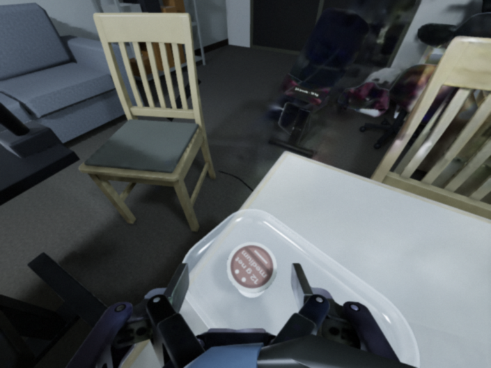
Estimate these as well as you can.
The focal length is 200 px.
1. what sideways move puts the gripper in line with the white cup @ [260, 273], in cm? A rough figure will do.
right by 2
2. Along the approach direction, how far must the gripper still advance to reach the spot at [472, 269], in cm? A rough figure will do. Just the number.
5
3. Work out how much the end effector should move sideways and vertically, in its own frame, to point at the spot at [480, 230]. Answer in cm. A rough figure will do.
right by 33 / down by 1
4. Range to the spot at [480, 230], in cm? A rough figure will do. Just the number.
28
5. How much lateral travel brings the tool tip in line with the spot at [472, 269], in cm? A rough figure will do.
right by 28
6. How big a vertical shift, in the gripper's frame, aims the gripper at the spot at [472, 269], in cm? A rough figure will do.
down by 4
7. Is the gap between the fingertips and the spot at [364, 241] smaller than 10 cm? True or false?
False.
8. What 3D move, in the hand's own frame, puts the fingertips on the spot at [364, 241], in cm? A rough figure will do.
right by 16 / down by 2 / forward by 8
